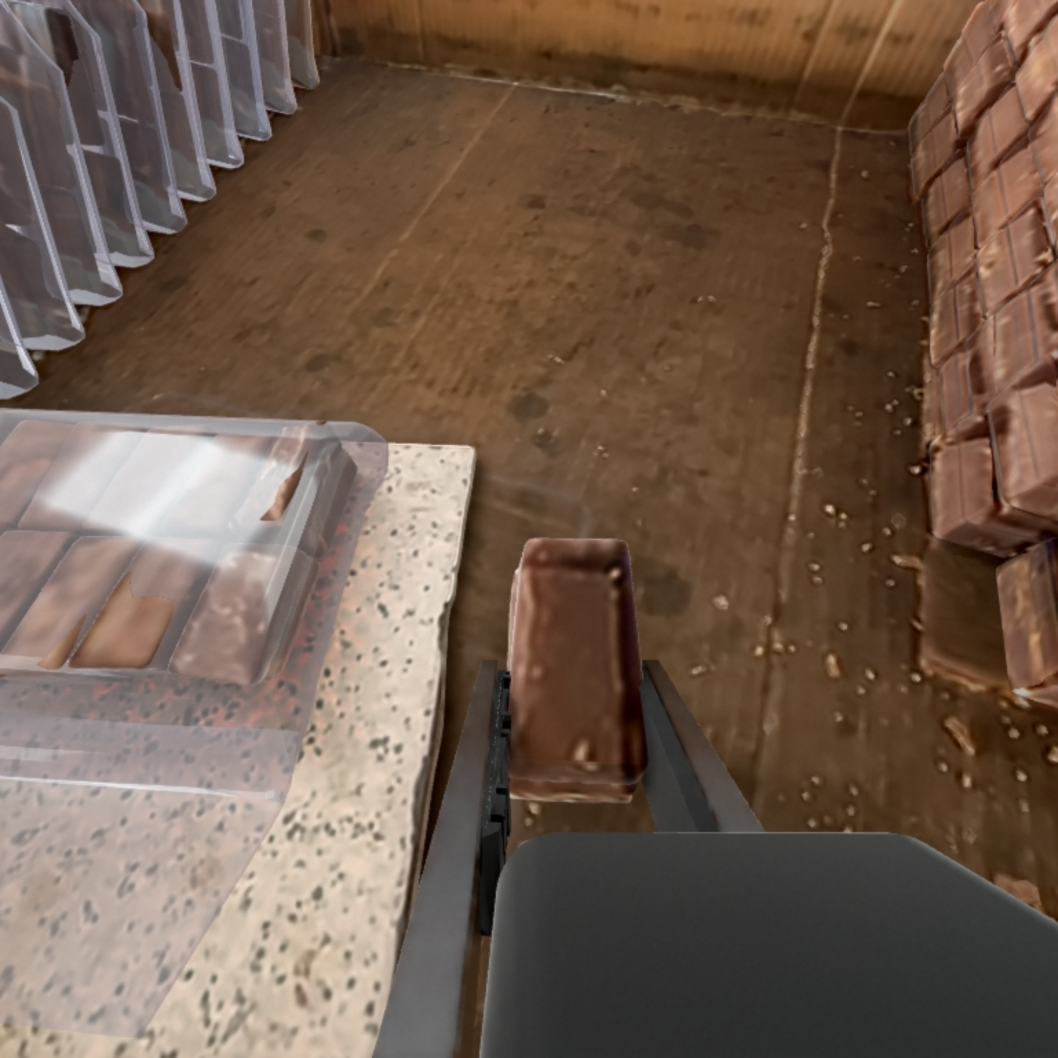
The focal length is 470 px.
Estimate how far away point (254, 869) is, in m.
0.153
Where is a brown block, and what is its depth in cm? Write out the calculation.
Position in the image: (584, 699)
Endpoints: (575, 538), (579, 801)
Apparent size = √((579 − 575)² + (801 − 538)²) = 263 px
Actual size ≈ 6.1 cm
Depth = focal length × actual size ÷ apparent size = 470 × 6.1 ÷ 263 = 10.9 cm
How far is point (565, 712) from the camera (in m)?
0.099
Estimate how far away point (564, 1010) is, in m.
0.014
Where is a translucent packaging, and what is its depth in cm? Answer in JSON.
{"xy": [199, 48], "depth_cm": 32.0}
